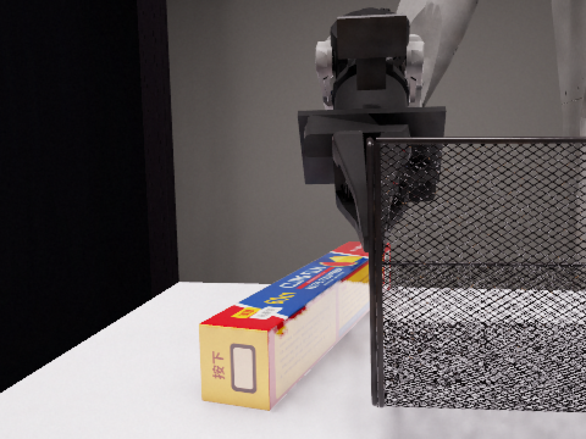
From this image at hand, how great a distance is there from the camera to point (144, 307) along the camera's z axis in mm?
644

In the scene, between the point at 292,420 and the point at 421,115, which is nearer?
the point at 292,420

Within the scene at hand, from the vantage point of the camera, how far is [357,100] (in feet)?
1.457

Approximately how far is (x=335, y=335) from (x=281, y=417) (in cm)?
13.9

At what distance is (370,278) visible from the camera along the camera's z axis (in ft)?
1.081

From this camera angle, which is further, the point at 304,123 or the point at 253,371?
the point at 304,123

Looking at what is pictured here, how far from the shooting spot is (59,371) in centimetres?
46.9

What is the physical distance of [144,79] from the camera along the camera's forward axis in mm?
2158

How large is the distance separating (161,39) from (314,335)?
1893 mm

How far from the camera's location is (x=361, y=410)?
38.8cm

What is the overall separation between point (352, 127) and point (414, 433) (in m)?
0.200

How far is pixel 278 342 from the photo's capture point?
39.9 cm

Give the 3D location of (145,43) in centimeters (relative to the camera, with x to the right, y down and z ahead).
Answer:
(-51.0, -61.3, 213.8)

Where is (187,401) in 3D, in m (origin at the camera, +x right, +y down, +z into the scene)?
(-0.070, 0.121, 0.408)

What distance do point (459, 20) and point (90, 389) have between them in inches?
29.63

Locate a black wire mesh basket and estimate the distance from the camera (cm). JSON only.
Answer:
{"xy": [372, 157], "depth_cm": 32.3}

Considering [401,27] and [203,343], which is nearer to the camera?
[401,27]

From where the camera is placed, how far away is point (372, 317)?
0.331 m
